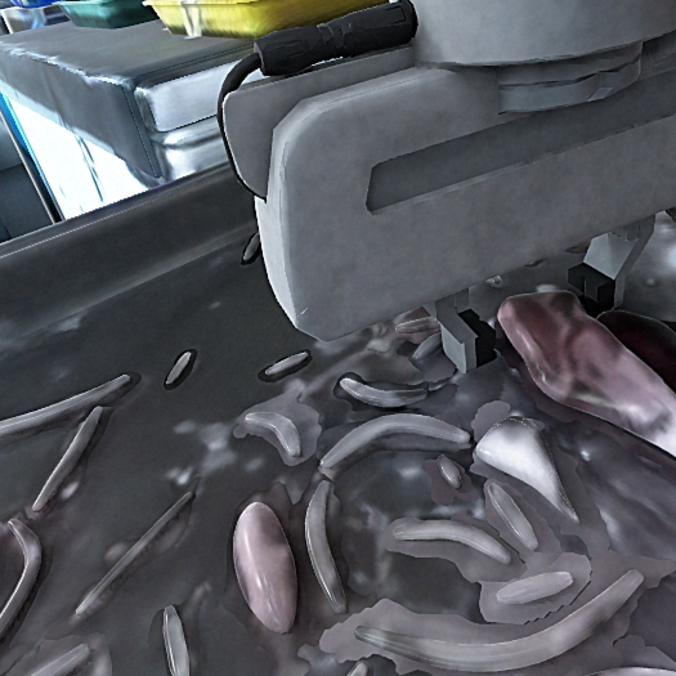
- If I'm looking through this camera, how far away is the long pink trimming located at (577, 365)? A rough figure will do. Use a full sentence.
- The distance between the camera and the long pink trimming located at (577, 365) comes out to 0.21 metres.
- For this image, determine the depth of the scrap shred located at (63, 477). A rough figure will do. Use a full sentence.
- The scrap shred located at (63, 477) appears at a camera distance of 0.23 metres.
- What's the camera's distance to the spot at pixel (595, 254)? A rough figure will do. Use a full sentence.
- From where the picture was taken, the spot at pixel (595, 254) is about 0.24 metres away.
